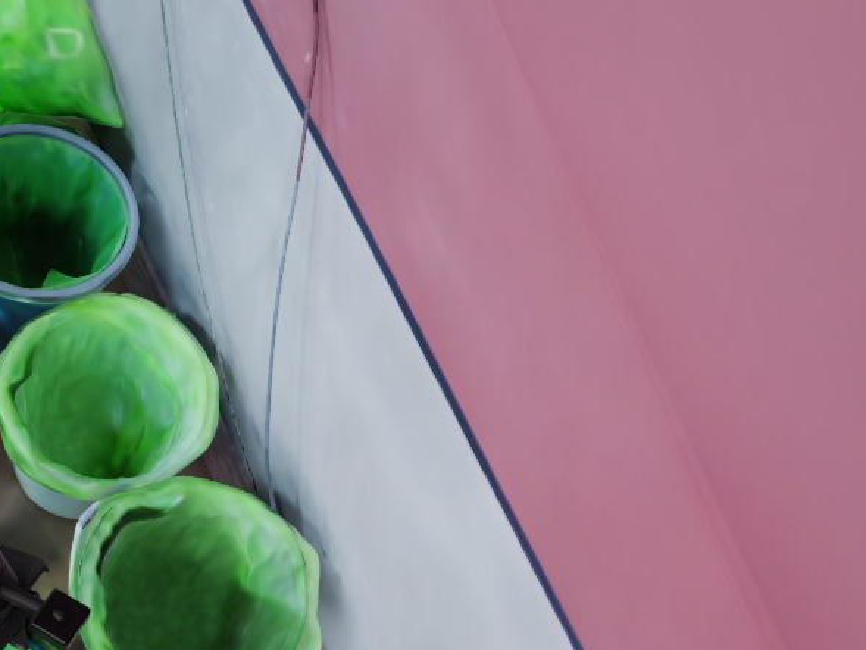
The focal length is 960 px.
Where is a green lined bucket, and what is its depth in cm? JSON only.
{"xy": [116, 418], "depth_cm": 143.4}
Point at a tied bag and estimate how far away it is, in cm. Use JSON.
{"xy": [28, 40], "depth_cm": 130.9}
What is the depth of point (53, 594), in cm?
89.9
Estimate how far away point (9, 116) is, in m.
1.446
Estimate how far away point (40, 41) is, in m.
1.322
